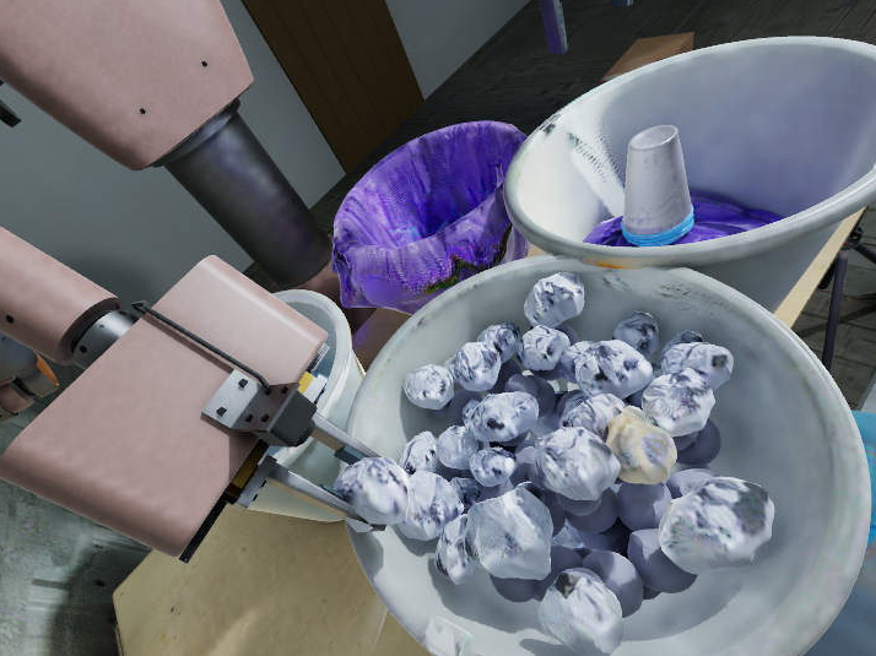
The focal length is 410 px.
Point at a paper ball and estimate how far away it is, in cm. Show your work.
Pixel: (378, 478)
Opposite edges: (364, 458), (383, 523)
Apparent size = sqrt((383 - 364)**2 + (523 - 458)**2) = 68 px
Physical size ~ 3.8 cm
Distance from the camera = focal length * physical size / apparent size = 410 * 3.8 / 68 = 22.9 cm
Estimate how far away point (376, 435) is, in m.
0.35
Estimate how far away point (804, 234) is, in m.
0.28
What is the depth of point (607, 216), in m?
0.56
